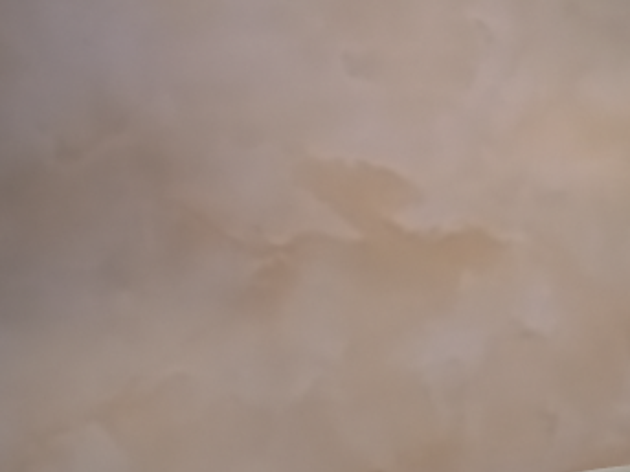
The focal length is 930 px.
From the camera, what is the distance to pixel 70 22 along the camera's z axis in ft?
0.74

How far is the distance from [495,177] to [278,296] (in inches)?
2.25

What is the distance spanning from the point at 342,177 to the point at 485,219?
1.36 inches

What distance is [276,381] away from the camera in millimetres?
207

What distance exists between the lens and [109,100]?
0.22 m

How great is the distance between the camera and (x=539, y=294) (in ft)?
0.69

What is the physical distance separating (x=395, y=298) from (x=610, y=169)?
0.195 feet

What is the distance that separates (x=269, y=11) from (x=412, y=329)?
82mm

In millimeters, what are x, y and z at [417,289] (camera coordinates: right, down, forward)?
(23, 12, 210)

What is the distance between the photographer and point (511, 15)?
0.735ft

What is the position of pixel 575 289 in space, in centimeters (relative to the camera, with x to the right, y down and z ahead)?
(6.0, 1.2, 20.9)

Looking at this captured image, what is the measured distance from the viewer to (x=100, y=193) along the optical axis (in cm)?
21.7

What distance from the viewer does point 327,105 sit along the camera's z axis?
220mm

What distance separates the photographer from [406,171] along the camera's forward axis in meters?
0.22

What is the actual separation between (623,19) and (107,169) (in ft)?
0.42

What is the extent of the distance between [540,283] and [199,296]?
0.254ft

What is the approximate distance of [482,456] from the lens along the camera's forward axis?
0.660 ft

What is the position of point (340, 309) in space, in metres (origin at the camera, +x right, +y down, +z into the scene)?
(0.006, 0.017, 0.210)
